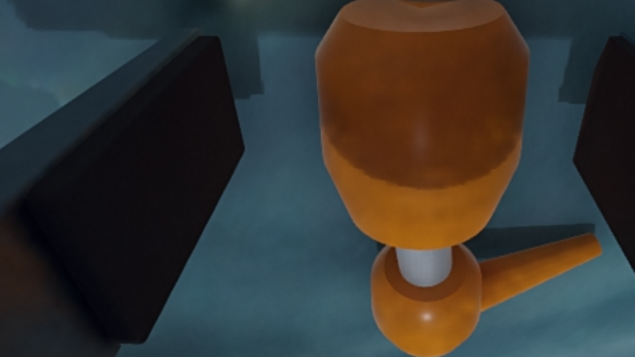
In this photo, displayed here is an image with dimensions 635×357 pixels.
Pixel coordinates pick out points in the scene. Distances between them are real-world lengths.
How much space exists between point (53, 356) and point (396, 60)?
0.155 ft

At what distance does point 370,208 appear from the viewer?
68mm

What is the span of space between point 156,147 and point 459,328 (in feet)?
0.237

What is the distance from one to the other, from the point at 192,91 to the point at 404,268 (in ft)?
0.181

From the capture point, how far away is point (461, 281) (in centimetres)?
9.2

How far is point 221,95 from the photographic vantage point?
7.5 cm

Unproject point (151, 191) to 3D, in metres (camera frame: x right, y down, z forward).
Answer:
(-0.018, 0.001, 0.056)

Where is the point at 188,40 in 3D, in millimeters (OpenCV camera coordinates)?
(-18, -22, 70)

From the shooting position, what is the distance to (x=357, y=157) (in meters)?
0.063

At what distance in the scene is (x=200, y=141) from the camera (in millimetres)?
68

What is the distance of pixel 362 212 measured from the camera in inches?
2.79

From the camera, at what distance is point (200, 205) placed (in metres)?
0.069

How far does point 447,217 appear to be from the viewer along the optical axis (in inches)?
2.54

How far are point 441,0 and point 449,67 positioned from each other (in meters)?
0.011

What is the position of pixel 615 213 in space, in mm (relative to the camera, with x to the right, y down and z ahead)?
(45, 5, 59)

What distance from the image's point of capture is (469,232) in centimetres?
7.0

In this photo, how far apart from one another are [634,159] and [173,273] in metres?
0.064

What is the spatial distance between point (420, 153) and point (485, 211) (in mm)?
19
